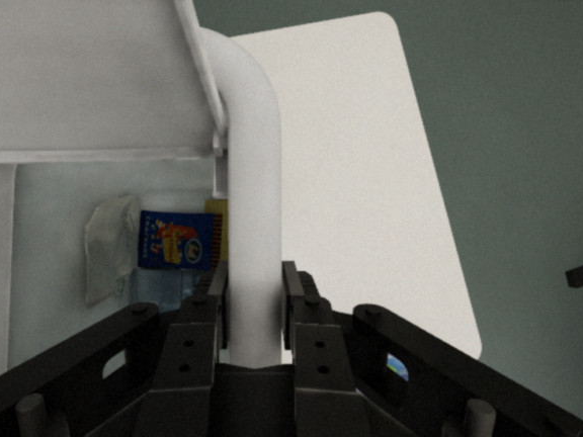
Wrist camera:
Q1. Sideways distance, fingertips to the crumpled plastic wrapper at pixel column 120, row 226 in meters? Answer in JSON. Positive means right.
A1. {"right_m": -0.158}

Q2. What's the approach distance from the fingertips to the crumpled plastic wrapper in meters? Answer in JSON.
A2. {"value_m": 0.235}

